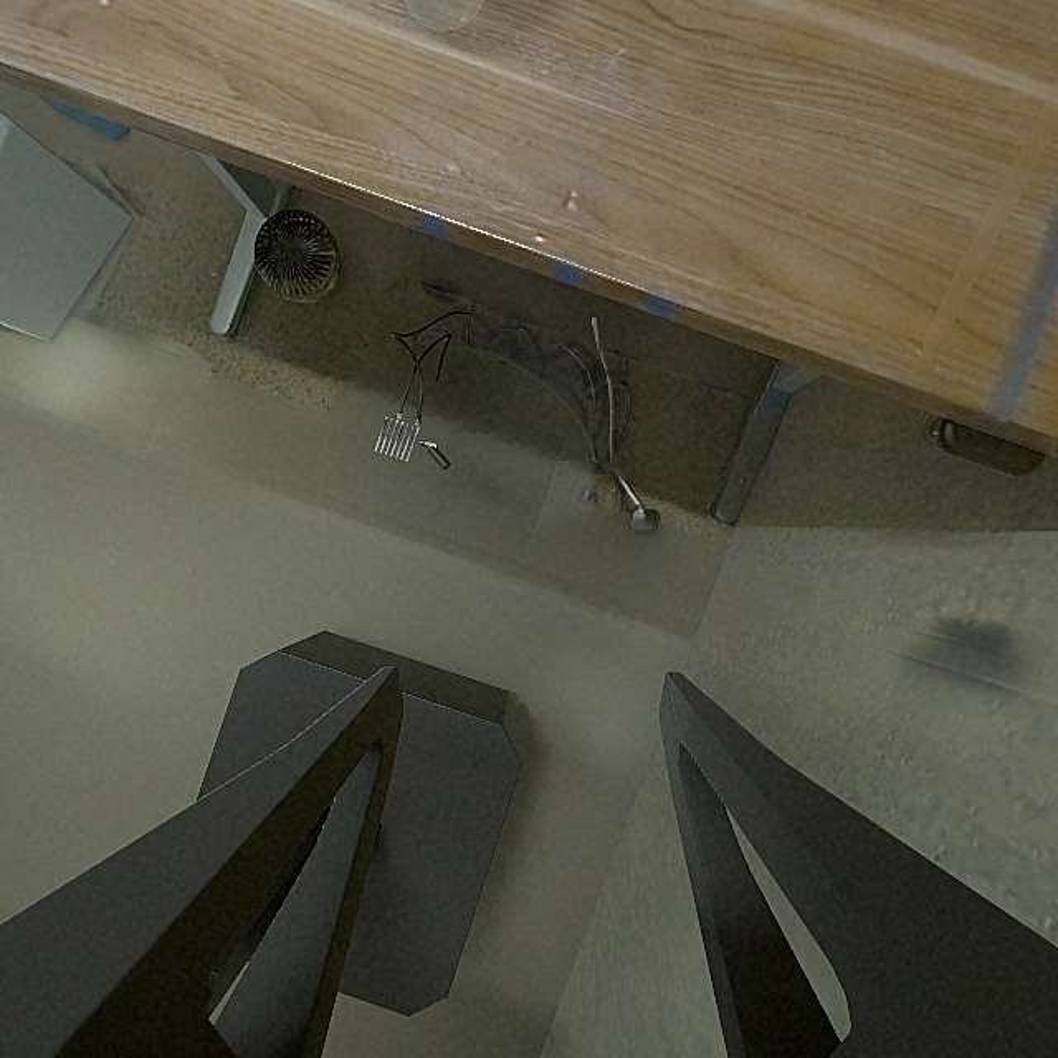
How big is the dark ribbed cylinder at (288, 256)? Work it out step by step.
Real span ≈ 22.1 cm
Endpoints: (254, 256), (340, 256)
Span in the image = 340 − 254 = 86 px
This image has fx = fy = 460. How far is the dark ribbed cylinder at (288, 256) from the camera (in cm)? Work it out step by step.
Depth = focal length × real span ÷ span in the image = 460 × 22.1 ÷ 86 = 118.2 cm
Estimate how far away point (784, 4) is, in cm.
31.4
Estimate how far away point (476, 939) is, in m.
1.158
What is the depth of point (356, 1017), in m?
1.158
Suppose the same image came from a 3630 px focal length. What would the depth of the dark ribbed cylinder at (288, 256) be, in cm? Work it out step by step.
Depth = focal length × real span ÷ span in the image = 3630 × 22.1 ÷ 86 = 932.8 cm
